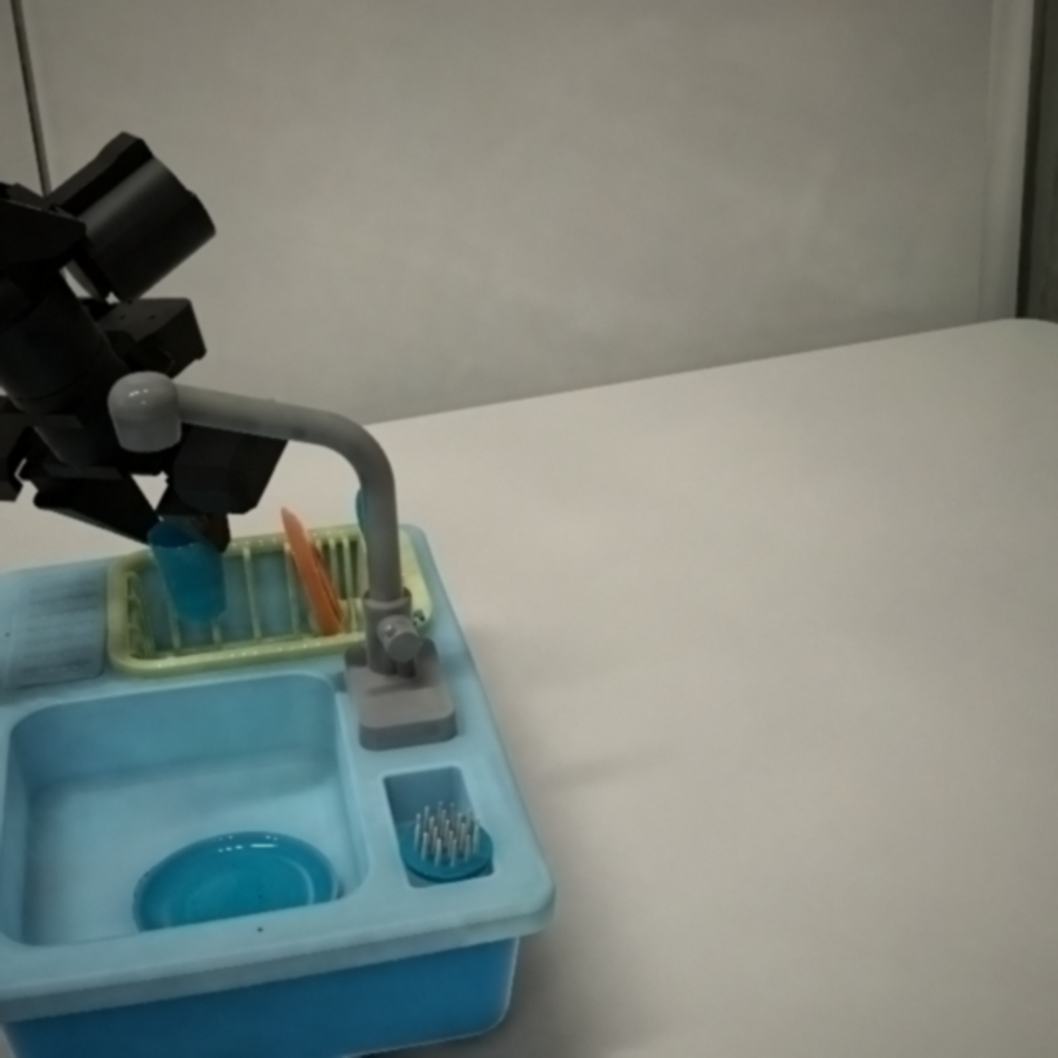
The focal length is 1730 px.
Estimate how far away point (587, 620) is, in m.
1.17
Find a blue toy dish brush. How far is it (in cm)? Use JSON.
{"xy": [443, 852], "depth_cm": 78.8}
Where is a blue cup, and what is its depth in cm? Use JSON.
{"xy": [207, 582], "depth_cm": 97.6}
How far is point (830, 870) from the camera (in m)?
0.93
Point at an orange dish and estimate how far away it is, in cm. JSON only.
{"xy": [309, 567], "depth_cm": 97.2}
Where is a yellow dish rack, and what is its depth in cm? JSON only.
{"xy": [273, 650], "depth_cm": 94.5}
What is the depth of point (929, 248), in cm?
160.5
